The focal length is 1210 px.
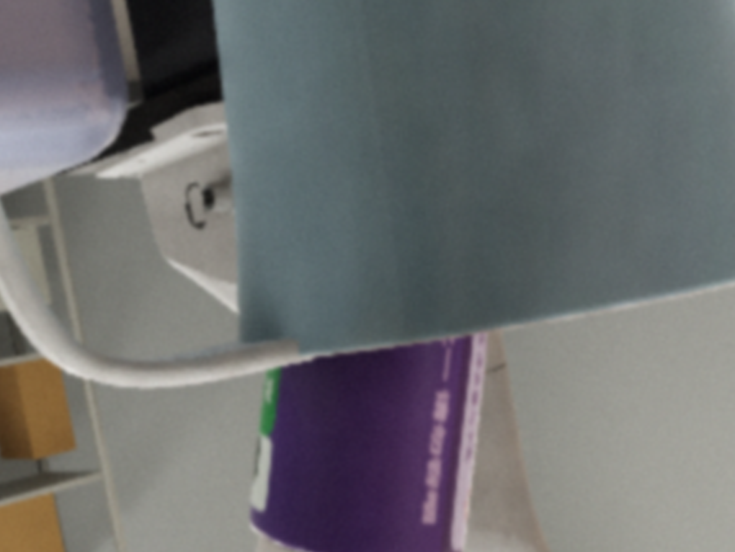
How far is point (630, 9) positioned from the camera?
0.489 feet

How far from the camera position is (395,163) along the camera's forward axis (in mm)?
148

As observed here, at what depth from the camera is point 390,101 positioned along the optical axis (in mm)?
148

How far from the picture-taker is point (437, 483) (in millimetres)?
173

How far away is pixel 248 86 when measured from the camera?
16.4cm

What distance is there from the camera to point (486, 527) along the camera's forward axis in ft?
1.839

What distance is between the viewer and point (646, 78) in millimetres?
149

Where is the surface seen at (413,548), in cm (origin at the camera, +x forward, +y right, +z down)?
(17.0, 0.7, 3.9)

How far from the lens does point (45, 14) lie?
18.81 inches

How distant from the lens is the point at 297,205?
15.7 centimetres

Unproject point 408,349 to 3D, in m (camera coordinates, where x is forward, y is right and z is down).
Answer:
(0.170, 0.006, 0.010)
